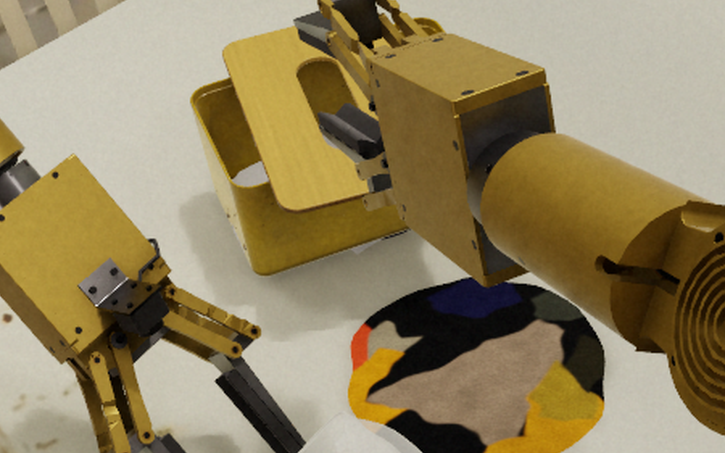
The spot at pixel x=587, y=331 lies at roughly 821 mm from the camera.
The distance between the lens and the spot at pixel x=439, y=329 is 829 mm.
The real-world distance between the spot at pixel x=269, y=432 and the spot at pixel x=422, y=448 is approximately 109 mm.
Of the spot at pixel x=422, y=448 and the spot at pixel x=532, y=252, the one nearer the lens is the spot at pixel x=532, y=252.
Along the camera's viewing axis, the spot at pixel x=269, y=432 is 717 mm out.
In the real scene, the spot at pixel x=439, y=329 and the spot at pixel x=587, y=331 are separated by 102 mm, point to point.
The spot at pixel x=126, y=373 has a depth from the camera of 660 mm.
